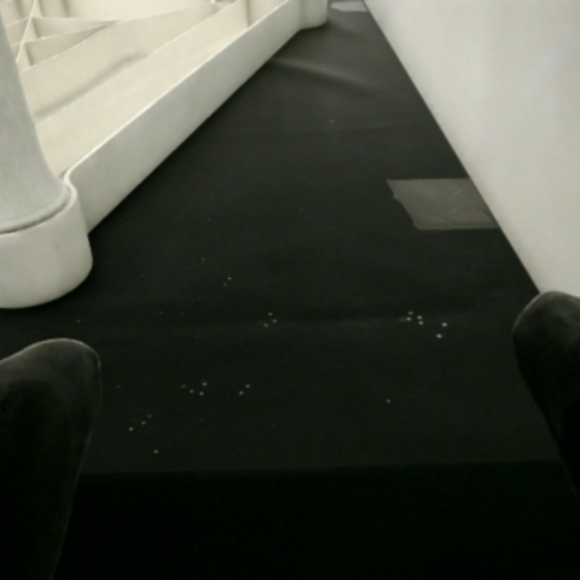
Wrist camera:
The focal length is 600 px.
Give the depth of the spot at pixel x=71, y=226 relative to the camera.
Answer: 27.1 cm
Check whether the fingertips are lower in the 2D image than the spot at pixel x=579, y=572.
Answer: nope
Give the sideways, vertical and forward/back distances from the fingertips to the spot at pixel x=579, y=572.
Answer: right by 9.5 cm, down by 11.0 cm, forward by 3.2 cm
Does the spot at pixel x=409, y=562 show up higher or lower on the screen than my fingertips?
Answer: lower
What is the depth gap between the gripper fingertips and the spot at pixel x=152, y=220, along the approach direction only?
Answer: 23.3 cm
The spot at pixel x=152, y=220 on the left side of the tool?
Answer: yep
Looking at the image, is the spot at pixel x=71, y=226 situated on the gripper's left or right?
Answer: left
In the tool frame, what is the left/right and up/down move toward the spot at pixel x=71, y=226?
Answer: left by 8.7 cm, down by 4.3 cm
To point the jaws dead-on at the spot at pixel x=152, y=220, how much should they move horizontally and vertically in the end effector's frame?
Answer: left by 6.0 cm, down by 6.5 cm
